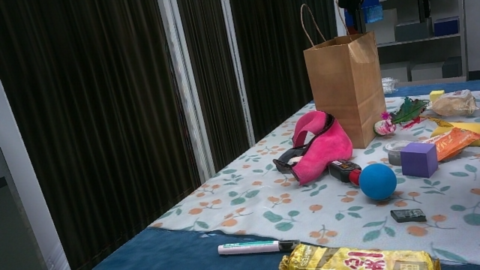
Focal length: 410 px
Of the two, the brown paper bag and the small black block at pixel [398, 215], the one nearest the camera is the small black block.
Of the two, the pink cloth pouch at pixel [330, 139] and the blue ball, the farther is the pink cloth pouch.
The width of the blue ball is 6 centimeters.
